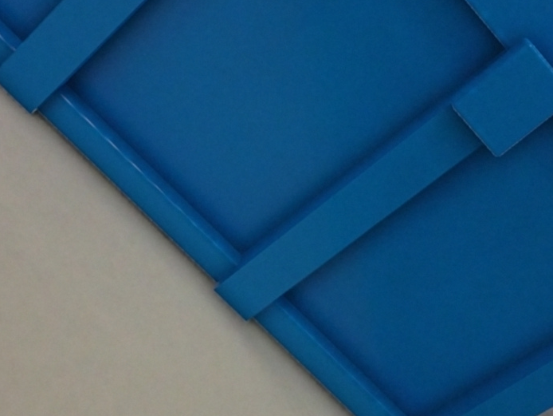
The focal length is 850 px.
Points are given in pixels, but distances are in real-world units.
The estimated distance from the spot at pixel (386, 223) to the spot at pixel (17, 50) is 4 inches.
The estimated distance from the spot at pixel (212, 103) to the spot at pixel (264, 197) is 1 inch.
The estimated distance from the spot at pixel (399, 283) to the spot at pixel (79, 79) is 4 inches.
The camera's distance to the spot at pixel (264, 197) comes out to 9 inches.
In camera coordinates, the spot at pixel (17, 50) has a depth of 8 inches.
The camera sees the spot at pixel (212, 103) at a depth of 9 inches.
